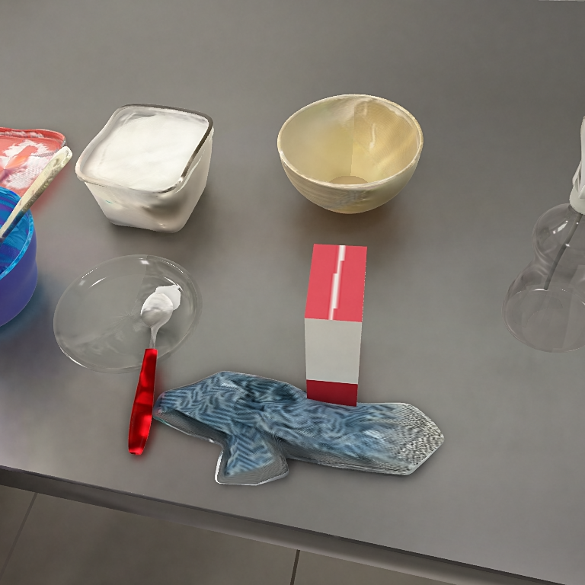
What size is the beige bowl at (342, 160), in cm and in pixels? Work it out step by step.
Physical size ≈ 14.2 cm
Edge pixels: (286, 174), (421, 129)
Size in pixels = √((421 − 286)² + (174 − 129)²) = 142 px
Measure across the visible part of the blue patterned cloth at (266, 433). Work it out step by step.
Physical size ≈ 23.0 cm
Edge pixels: (153, 417), (429, 456)
Size in pixels = √((429 − 153)² + (456 − 417)²) = 279 px
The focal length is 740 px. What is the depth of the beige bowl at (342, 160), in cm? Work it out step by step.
Depth = focal length × physical size ÷ size in pixels = 740 × 14.2 ÷ 142 = 74.0 cm
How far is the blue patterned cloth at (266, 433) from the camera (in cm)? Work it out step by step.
Depth = focal length × physical size ÷ size in pixels = 740 × 23.0 ÷ 279 = 61.0 cm
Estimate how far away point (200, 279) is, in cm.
74.6
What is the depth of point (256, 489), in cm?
59.3
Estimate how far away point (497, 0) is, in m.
1.00
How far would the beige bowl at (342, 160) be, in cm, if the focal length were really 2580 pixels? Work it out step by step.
Depth = focal length × physical size ÷ size in pixels = 2580 × 14.2 ÷ 142 = 258.0 cm
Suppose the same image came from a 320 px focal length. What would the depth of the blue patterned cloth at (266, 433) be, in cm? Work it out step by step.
Depth = focal length × physical size ÷ size in pixels = 320 × 23.0 ÷ 279 = 26.4 cm
